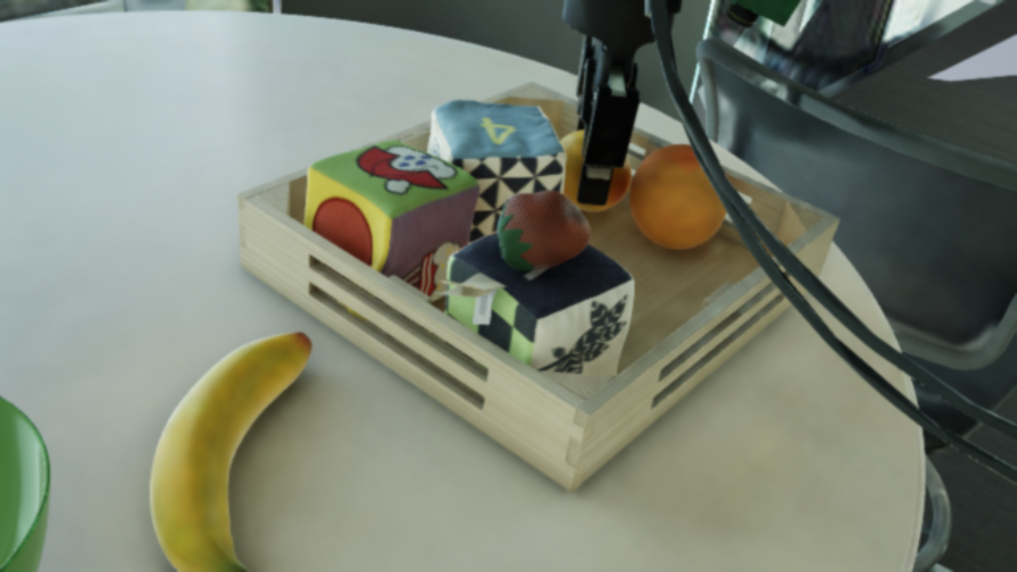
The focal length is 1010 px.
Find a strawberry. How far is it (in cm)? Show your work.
Location: (544, 237)
Opposite edges: (498, 236), (587, 221)
Size in the image = √((587 - 498)² + (236 - 221)²) = 90 px
True size ≈ 4.9 cm
Distance = focal length × true size / size in the image = 1010 × 4.9 / 90 = 55.0 cm
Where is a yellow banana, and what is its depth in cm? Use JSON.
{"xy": [199, 458], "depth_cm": 47.5}
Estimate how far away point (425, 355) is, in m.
0.578
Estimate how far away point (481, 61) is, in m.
1.009
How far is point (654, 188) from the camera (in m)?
0.709
